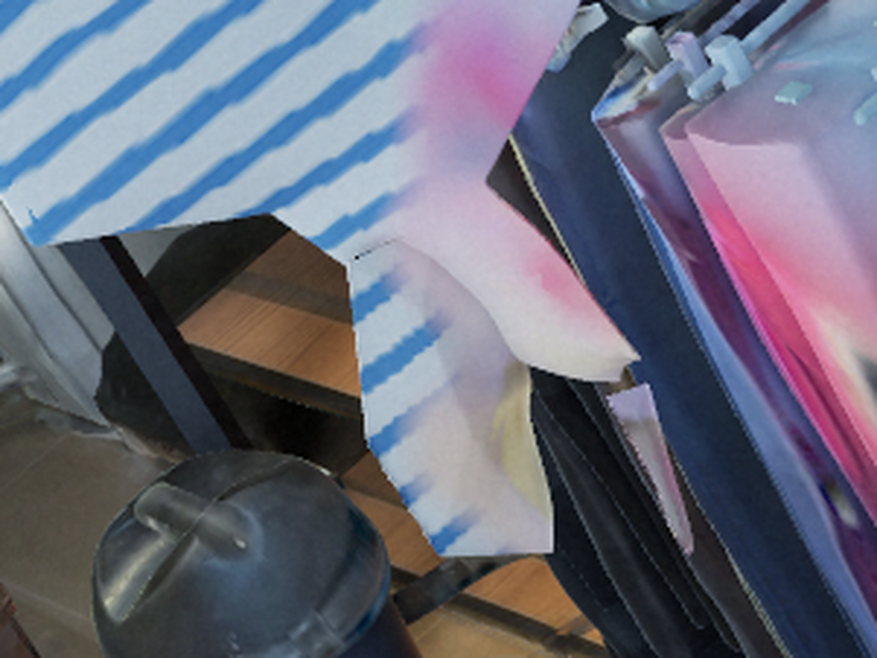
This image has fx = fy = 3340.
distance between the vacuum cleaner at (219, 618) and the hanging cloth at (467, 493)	0.8 m
